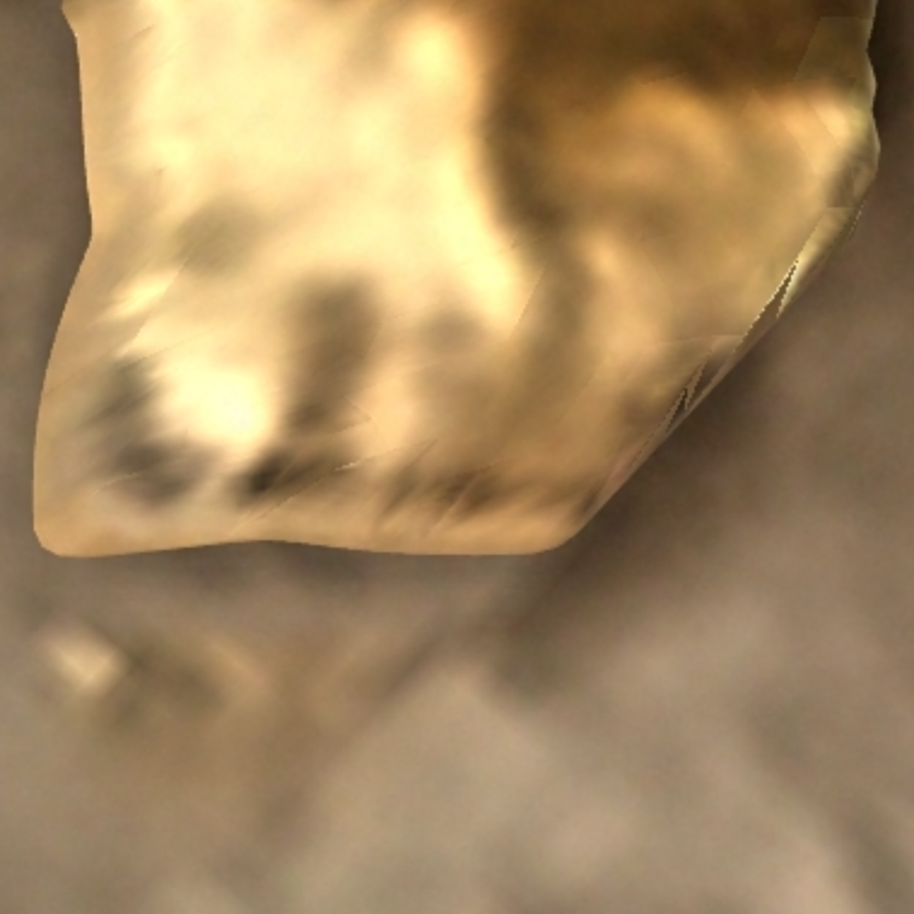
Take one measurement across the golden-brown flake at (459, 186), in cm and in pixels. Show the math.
Actual span ≈ 5.0 cm
Edge pixels: (87, 189), (872, 184)
Apparent span = √((872 - 87)² + (189 - 184)²) = 785 px
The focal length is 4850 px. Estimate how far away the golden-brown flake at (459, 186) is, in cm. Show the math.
Distance = focal length · actual span / apparent span = 4850 · 5.0 / 785 = 30.9 cm
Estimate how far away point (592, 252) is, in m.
0.29
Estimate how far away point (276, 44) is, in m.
0.30
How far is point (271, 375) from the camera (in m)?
0.29
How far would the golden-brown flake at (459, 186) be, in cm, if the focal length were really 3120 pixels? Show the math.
Distance = focal length · actual span / apparent span = 3120 · 5.0 / 785 = 19.9 cm
